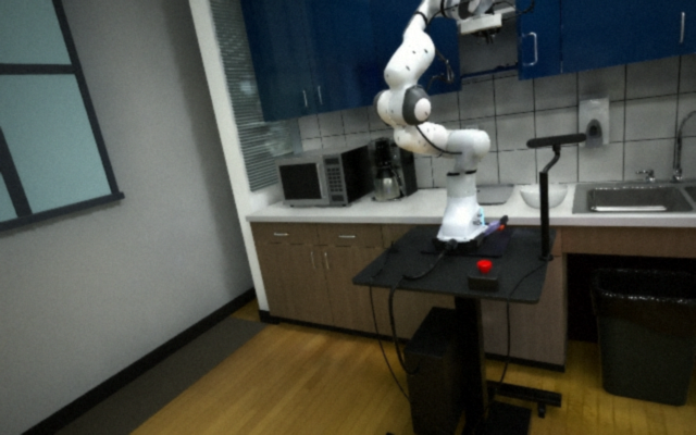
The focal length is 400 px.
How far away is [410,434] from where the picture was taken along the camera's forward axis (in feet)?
5.814

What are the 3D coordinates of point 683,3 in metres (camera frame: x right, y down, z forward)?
(1.251, -0.797, 1.497)

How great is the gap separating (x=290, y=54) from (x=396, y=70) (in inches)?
54.38

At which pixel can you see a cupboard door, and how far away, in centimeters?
(275, 17), 238.2 centimeters

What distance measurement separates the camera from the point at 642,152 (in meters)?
1.993

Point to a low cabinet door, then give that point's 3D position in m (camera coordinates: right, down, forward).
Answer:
[300,265], at (-0.302, 0.309, 2.562)

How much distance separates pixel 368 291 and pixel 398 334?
30.1 cm

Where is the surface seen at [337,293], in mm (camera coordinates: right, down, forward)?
(-64, 466, 2475)

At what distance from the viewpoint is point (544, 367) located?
2037mm

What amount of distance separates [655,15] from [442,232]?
1166mm

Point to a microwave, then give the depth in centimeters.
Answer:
[306, 178], 250.6 centimeters

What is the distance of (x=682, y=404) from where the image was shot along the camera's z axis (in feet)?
5.540

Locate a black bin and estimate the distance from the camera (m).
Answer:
(635, 321), 1.643 m

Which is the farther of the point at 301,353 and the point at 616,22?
the point at 301,353

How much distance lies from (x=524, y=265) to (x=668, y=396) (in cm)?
104.2

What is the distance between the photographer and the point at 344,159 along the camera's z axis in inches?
93.36

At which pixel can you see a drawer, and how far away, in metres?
(283, 232), 2.550 metres

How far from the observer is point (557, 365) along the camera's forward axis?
2.001 metres

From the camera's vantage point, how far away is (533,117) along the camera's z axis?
7.172 ft

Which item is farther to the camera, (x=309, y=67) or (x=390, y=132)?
(x=390, y=132)

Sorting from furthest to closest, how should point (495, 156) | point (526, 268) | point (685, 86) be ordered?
1. point (495, 156)
2. point (685, 86)
3. point (526, 268)

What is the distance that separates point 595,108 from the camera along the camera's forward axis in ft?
6.421
